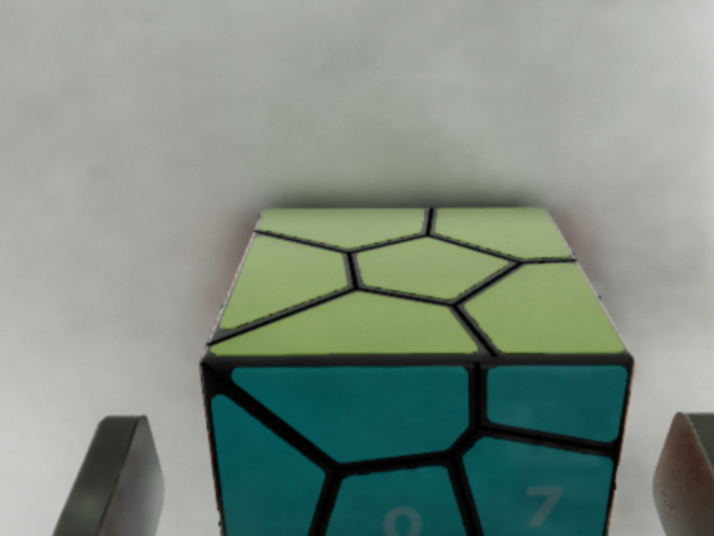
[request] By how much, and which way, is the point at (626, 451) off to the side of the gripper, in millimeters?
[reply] Probably 53 mm to the right.
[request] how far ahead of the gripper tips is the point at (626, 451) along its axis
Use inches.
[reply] 0.7 in or so.
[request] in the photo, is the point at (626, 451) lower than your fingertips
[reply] Yes.
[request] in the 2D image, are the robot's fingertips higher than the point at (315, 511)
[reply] Yes.
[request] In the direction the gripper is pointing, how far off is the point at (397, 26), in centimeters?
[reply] It's 3.8 cm.
